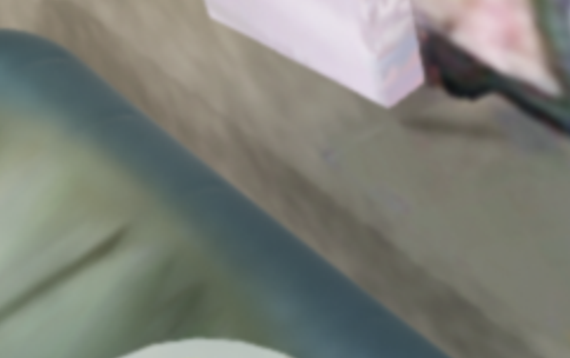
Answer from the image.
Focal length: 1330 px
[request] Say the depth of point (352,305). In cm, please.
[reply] Depth: 45.8 centimetres.
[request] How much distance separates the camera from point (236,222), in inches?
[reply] It's about 18.9 inches away.
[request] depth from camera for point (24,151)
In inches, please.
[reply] Estimated at 19.7 inches.
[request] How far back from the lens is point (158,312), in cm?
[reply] Depth: 45.0 centimetres.
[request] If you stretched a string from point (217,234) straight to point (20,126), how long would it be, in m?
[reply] About 0.096 metres apart.
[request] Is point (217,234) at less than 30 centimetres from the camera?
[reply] No
